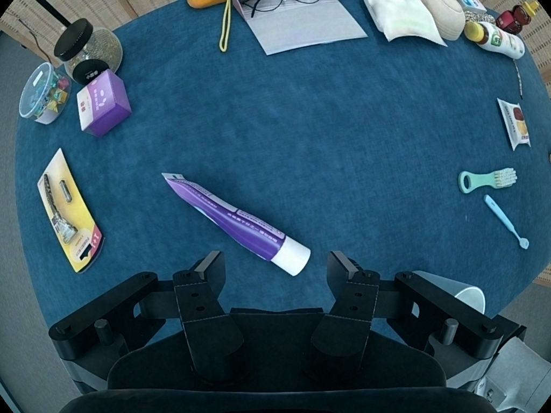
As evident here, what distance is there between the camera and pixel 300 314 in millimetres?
67

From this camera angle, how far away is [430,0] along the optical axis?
214 millimetres

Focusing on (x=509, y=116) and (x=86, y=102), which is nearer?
(x=86, y=102)

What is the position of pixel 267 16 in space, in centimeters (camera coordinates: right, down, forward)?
(-1.2, -27.1, 25.0)

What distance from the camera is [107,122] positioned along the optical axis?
0.234 m

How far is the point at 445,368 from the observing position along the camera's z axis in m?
0.039

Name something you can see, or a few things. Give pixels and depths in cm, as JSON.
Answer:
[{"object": "purple toothpaste tube", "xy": [234, 220], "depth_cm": 21.7}, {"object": "yellow razor pack", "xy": [66, 196], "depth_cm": 23.6}, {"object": "jar", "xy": [105, 43], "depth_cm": 19.3}, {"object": "yellow tape measure", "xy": [193, 5], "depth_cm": 24.0}, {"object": "green brush", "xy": [495, 179], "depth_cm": 25.0}, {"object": "white bottle", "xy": [478, 43], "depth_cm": 24.2}]

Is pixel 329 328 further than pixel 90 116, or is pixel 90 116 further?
pixel 90 116

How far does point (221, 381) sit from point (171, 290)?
0.198ft

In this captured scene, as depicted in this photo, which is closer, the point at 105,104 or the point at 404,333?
the point at 404,333

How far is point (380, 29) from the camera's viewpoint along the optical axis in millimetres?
240

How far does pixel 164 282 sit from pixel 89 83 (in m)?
0.313

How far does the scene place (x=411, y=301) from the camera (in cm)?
8.3

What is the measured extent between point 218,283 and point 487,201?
1.283 ft

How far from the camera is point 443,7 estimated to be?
0.206 meters

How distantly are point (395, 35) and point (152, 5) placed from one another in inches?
37.84

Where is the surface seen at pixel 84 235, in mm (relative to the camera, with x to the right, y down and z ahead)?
(-271, 41, 245)

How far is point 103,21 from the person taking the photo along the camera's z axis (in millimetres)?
538
